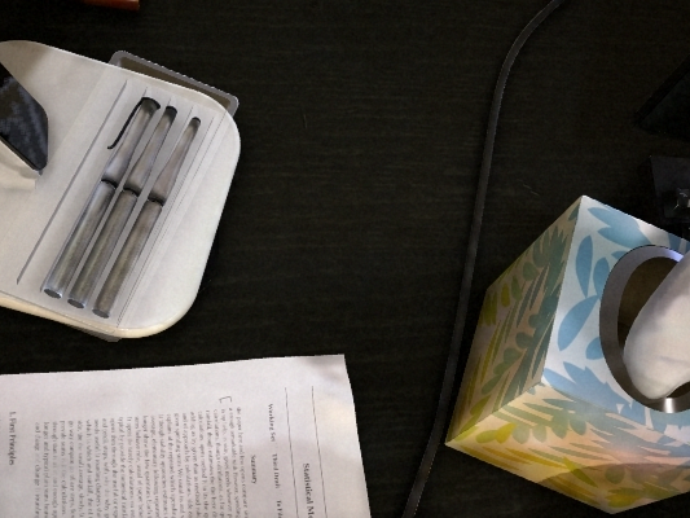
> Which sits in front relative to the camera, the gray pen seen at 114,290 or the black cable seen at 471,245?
The gray pen
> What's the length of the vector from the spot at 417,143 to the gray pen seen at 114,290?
23.8cm
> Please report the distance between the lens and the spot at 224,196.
52.8cm
